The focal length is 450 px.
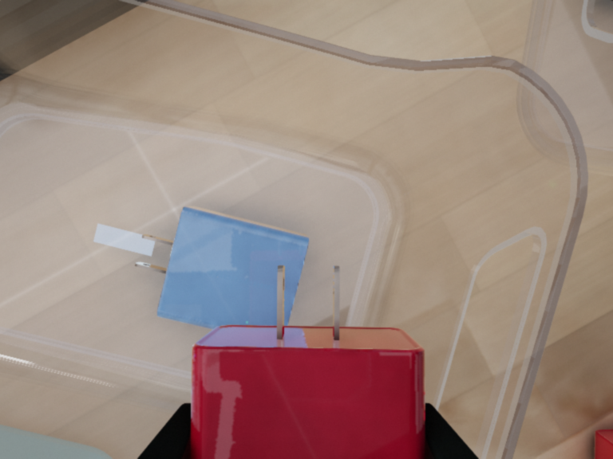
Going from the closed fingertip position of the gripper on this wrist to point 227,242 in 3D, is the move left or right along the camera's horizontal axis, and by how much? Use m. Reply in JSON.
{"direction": "left", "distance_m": 0.033}

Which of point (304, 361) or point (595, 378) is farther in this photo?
point (595, 378)

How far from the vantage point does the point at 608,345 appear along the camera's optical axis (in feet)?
0.77

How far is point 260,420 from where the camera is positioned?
88mm

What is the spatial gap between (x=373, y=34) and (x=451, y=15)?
3.9cm

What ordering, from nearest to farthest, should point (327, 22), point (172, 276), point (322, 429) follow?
point (322, 429) < point (172, 276) < point (327, 22)

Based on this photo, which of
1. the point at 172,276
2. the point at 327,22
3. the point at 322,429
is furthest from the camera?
the point at 327,22

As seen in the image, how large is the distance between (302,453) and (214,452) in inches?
0.69

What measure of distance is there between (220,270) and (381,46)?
5.22 inches

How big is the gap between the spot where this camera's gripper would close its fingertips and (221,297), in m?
0.09

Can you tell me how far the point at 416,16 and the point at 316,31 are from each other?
4.9 centimetres

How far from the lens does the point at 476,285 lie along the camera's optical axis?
0.23 m

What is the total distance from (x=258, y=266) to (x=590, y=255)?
0.561 feet

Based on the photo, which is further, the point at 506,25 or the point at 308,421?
the point at 506,25

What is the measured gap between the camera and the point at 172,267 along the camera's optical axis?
0.601 ft

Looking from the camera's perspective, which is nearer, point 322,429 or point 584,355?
point 322,429

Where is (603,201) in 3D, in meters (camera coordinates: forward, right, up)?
(0.230, 0.150, 0.014)

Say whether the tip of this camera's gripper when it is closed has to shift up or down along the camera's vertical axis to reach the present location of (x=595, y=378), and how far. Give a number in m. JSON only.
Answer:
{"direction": "down", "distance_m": 0.033}

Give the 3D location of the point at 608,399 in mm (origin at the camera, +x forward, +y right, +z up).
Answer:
(236, 157, -89)

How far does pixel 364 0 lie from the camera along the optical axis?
0.22 metres

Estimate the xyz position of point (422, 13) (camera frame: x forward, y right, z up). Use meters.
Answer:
(0.219, 0.056, 0.105)

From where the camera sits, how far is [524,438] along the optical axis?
234mm

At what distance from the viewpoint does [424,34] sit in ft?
0.72

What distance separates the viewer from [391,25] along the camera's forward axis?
0.717 ft

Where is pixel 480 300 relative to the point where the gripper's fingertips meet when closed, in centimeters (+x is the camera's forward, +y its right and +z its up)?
(12.3, 8.8, 0.9)

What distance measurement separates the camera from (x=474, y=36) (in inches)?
8.71

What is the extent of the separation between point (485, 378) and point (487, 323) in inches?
1.13
